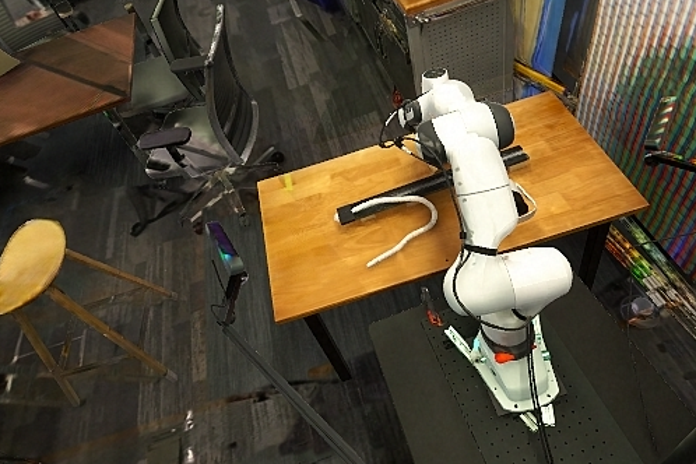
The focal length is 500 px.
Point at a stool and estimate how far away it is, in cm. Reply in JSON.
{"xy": [14, 287], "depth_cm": 179.8}
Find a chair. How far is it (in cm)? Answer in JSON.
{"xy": [232, 129], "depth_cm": 246.8}
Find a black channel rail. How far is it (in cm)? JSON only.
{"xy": [432, 187], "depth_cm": 167.9}
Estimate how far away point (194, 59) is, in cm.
267.1
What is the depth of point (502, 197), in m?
0.99
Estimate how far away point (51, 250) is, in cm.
188.5
